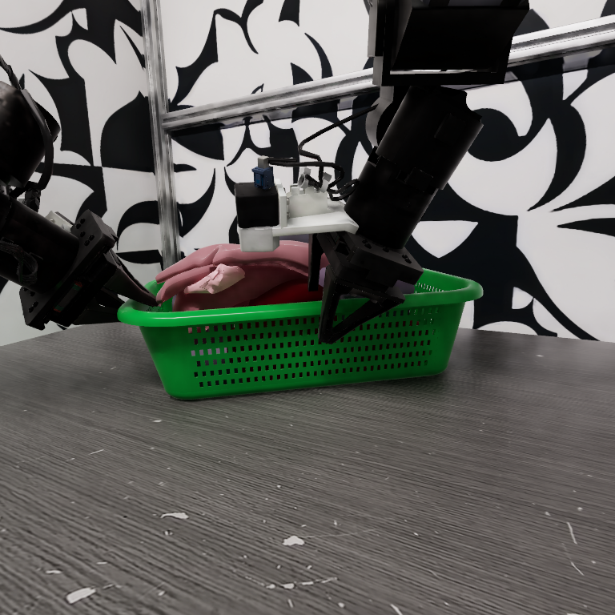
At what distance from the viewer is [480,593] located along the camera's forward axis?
0.194 meters

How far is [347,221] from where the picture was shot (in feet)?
1.024

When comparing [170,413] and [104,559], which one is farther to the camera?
[170,413]

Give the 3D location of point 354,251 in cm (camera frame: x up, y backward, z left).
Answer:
(4.0, -29.7, -3.4)

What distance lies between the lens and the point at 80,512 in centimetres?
25.6

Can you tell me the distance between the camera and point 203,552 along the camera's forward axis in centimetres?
22.3

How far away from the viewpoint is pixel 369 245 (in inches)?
12.09

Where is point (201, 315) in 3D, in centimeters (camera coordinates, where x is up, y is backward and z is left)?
(-0.7, -35.6, 9.1)

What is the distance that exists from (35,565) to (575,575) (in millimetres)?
274

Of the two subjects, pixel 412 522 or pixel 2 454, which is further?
pixel 2 454

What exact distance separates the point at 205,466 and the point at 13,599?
0.410ft

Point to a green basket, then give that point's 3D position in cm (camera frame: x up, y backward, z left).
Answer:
(170, 350), at (-3.9, -38.1, 12.6)

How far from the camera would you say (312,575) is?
20.6 centimetres

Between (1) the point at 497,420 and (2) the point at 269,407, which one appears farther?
(2) the point at 269,407

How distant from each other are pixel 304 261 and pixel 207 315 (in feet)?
0.365

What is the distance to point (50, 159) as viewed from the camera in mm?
312

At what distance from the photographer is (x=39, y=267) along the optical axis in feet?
1.089

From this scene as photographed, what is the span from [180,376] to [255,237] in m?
0.165
